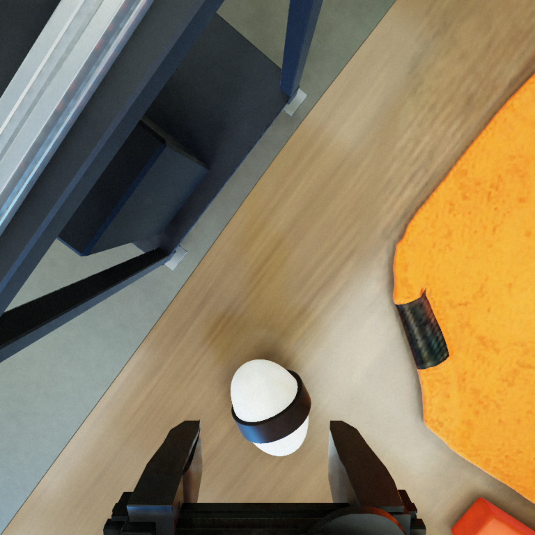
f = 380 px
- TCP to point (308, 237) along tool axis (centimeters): 4.9
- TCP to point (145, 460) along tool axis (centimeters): 5.1
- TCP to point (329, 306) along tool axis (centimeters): 5.0
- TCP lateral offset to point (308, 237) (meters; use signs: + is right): 0.022
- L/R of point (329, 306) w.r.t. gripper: right
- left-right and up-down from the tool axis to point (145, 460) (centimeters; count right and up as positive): [-7.1, -4.4]
